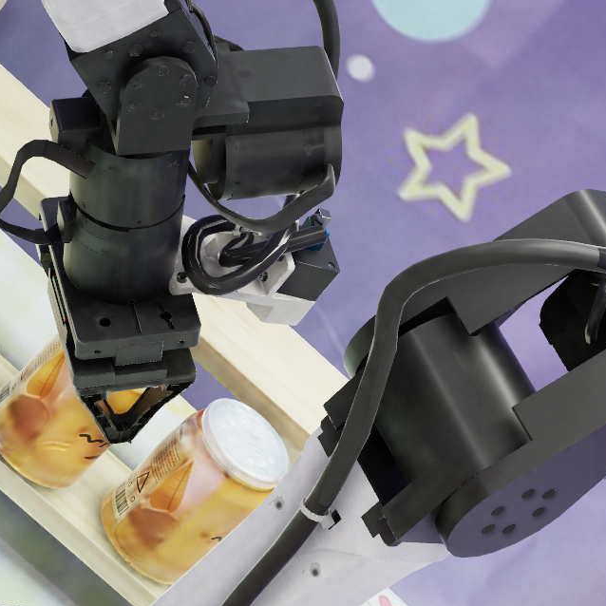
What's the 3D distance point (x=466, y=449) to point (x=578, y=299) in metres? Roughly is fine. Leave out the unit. 0.08
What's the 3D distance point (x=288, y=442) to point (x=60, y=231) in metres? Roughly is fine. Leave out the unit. 0.22
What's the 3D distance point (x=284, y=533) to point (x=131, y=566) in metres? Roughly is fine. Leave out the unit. 0.40
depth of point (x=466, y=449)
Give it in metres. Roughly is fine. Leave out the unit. 1.04
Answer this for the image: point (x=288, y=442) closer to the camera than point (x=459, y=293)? no
